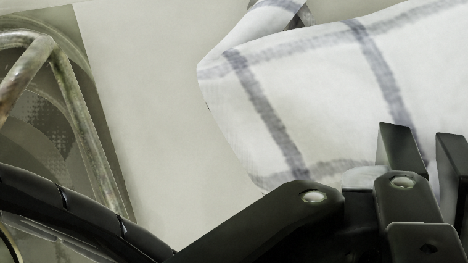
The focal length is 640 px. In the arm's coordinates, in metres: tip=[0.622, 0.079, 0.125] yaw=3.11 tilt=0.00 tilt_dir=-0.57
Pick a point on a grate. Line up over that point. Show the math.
Grate: pixel (82, 120)
Where the gripper would land: (374, 66)
Error right in the picture ≈ -0.109 m
Error up in the picture ≈ -0.019 m
Picture right, in the arm's axes = (cos(yaw), sin(yaw)) = (cos(3.11), sin(3.11)) = (-1.000, 0.032)
Picture up, in the arm's axes = (-sin(yaw), cos(yaw)) = (-0.032, -1.000)
Move = error right × picture right + error up × picture up = -0.109 × (-1.000, 0.032) + (-0.019) × (-0.032, -1.000) = (0.110, 0.016) m
New position = tip + move = (0.622, 0.079) + (0.110, 0.016) = (0.732, 0.095) m
Distance to move = √(0.110² + 0.016²) = 0.111 m
Lined up to begin with (within 0.02 m)? 0.111 ≥ 0.02, so no
